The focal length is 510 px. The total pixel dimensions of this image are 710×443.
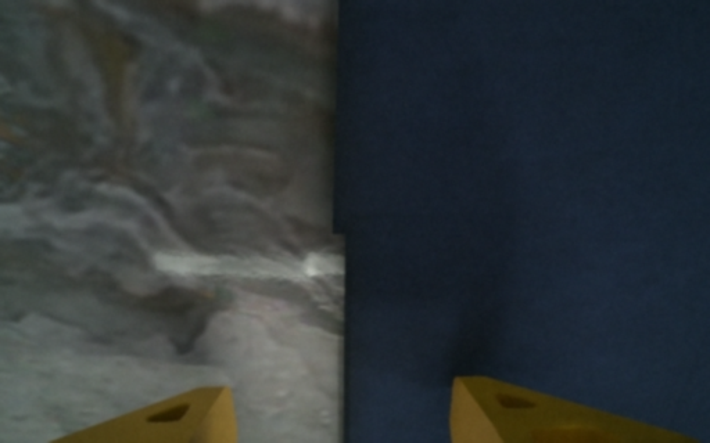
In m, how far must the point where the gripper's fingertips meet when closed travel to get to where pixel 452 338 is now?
0.02

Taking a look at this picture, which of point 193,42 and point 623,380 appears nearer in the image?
point 193,42

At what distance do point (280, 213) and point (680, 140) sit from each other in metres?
0.07

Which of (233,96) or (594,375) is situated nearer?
(233,96)

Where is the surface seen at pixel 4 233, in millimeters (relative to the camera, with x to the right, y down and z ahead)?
(-60, 2, 88)

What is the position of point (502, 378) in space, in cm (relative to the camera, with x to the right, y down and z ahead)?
(2.9, 3.1, 10.1)

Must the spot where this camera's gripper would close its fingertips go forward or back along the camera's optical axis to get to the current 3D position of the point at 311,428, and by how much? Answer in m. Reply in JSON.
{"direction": "forward", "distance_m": 0.018}

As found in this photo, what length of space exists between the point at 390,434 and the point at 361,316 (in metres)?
0.03

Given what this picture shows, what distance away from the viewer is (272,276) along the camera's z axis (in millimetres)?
94

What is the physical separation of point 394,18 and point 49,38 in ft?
0.16

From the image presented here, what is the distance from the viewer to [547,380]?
102 millimetres

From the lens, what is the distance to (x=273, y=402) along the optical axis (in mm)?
108

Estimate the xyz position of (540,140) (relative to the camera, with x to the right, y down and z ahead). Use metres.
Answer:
(0.029, -0.013, 0.079)

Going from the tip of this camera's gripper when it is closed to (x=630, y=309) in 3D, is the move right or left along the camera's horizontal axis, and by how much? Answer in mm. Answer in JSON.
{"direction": "right", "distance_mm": 53}

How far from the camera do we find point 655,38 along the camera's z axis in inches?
2.86

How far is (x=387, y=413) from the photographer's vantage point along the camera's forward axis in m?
0.10

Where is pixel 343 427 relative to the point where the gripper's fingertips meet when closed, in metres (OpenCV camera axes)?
(0.000, 0.011, 0.018)

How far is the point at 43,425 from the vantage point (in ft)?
0.36

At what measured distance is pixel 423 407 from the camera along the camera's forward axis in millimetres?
104

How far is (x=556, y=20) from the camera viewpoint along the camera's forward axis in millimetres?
71

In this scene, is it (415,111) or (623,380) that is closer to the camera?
(415,111)

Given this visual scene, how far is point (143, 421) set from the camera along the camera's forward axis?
0.08 metres

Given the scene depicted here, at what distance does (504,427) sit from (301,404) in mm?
51

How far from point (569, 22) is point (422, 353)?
6.1 centimetres

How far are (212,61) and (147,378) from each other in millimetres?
66
